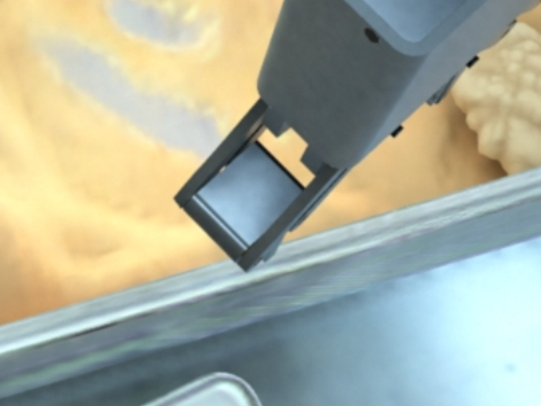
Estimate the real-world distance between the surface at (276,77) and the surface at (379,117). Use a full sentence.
A string stretched from the surface at (276,77) to the surface at (379,117) would measure 4.0 centimeters.
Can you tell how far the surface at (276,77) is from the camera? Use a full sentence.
The estimated depth of the surface at (276,77) from the camera is 57.4 centimeters.
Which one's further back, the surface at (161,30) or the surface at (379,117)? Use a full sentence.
Between the surface at (161,30) and the surface at (379,117), the more distant from the lens is the surface at (161,30).
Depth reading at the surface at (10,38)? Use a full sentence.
In camera coordinates, the surface at (10,38) has a depth of 95.5 centimeters.
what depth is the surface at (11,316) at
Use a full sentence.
The picture puts the surface at (11,316) at a depth of 87.0 centimeters.
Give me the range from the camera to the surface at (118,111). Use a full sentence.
Measured from the camera, the surface at (118,111) is 94.7 centimeters away.
